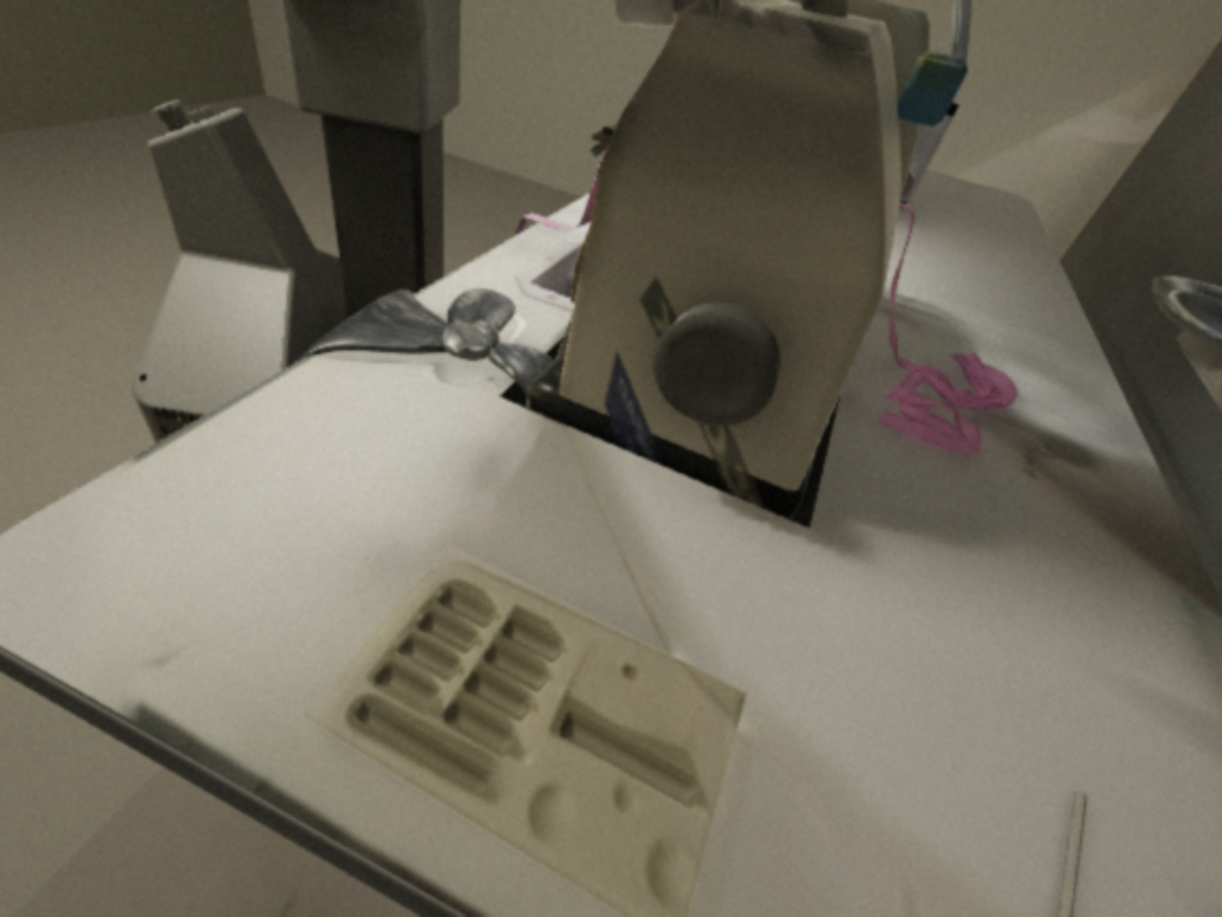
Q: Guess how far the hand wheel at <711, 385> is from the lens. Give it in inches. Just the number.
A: 11.6
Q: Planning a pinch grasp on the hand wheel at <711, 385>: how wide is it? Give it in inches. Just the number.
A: 2.4
